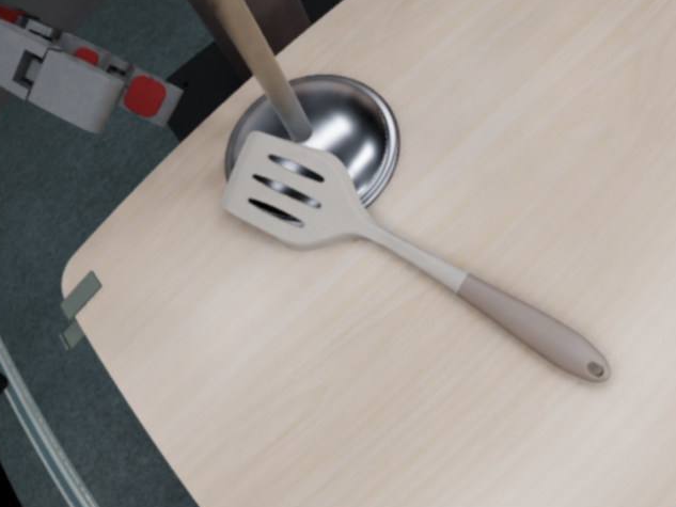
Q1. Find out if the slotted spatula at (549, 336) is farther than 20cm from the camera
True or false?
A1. True

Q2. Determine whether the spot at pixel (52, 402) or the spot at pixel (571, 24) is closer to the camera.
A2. The spot at pixel (571, 24)

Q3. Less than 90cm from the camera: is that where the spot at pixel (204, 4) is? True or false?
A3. True

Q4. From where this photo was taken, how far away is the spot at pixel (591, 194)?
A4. Roughly 35.1cm

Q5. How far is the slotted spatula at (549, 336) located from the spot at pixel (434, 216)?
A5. Roughly 12.0cm

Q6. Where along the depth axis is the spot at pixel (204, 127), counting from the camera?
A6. Roughly 44.4cm

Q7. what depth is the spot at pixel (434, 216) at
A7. Roughly 37.2cm

